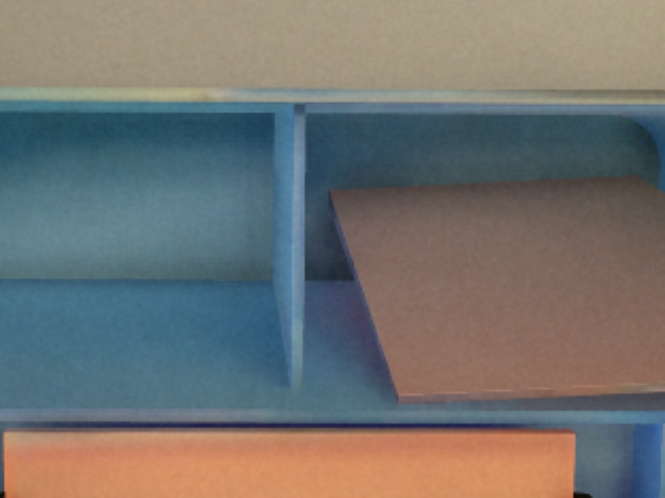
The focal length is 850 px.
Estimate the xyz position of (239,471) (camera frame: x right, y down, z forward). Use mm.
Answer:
(-12, 29, 115)

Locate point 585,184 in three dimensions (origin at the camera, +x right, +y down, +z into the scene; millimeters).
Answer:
(60, -16, 212)

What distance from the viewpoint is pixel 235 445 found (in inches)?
4.49

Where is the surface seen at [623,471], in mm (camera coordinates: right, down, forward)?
(43, 33, 134)

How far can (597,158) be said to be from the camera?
21.8 cm

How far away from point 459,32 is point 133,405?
0.135 m

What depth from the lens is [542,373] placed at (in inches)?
5.04

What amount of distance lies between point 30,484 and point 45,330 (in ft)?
0.165

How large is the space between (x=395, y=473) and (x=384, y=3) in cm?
13.0

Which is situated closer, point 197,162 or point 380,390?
point 380,390

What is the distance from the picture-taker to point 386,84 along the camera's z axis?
213mm

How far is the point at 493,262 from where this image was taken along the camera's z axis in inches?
6.56

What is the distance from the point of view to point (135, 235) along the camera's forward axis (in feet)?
0.686

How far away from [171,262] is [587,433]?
0.370ft

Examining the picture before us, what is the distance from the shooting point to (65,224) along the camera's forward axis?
0.679ft

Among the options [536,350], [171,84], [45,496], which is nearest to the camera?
[45,496]

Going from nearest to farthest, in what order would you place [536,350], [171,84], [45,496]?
1. [45,496]
2. [536,350]
3. [171,84]

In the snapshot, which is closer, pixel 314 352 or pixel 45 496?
pixel 45 496

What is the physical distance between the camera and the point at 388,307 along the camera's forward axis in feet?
0.488

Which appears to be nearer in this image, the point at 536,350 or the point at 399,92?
the point at 399,92

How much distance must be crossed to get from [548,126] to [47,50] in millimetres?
125

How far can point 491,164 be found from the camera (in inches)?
8.47

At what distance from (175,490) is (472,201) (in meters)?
0.111
